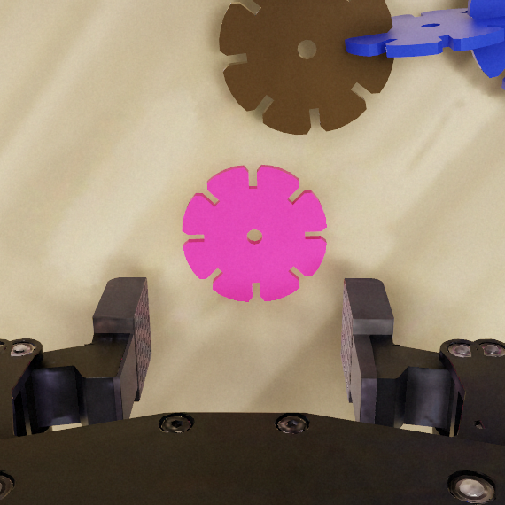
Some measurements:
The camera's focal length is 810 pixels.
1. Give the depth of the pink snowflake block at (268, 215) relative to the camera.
179 millimeters
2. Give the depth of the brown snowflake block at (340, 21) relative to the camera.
148 millimeters
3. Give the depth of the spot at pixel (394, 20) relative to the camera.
159 millimeters
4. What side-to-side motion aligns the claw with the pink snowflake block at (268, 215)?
right 5 millimeters
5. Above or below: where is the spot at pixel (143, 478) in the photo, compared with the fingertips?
below
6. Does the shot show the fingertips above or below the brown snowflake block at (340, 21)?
below
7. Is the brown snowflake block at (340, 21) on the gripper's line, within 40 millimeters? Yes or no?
no
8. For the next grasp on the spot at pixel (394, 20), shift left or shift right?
right
